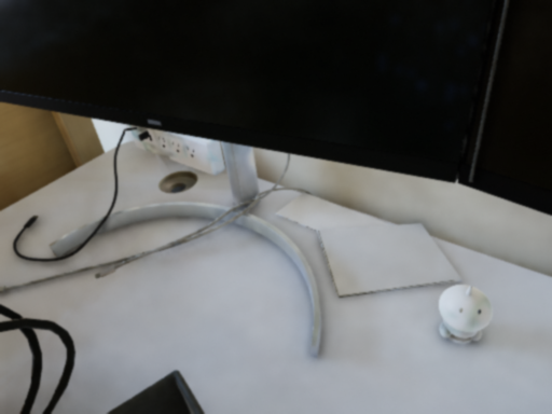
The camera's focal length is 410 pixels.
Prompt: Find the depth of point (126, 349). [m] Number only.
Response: 0.457

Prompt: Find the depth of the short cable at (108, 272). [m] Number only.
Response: 0.549

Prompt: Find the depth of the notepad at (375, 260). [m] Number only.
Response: 0.516

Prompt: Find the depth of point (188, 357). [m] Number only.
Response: 0.441

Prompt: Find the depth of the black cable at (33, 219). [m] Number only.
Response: 0.658

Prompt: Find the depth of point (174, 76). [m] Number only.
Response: 0.390

